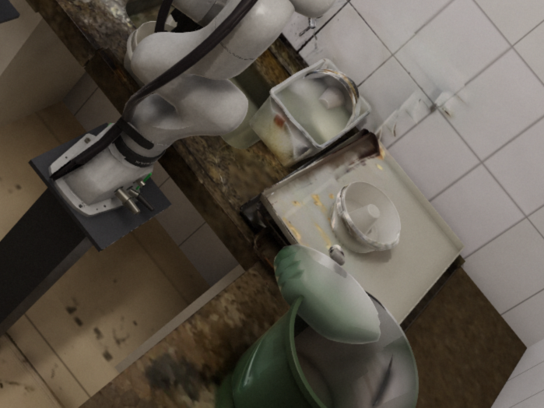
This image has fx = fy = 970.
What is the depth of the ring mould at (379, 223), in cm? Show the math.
True span ≈ 18.9 cm
Edges: (348, 185), (396, 245)
Span in pixels = √((396 − 348)² + (245 − 185)²) = 77 px
Depth = focal length × true span ÷ span in pixels = 970 × 18.9 ÷ 77 = 238.1 cm
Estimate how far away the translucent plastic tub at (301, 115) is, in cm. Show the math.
True span ≈ 20.5 cm
Edges: (282, 81), (332, 142)
Span in pixels = √((332 − 282)² + (142 − 81)²) = 79 px
Depth = focal length × true span ÷ span in pixels = 970 × 20.5 ÷ 79 = 251.7 cm
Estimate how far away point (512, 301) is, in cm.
274.2
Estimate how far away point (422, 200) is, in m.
2.691
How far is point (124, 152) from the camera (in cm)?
203.6
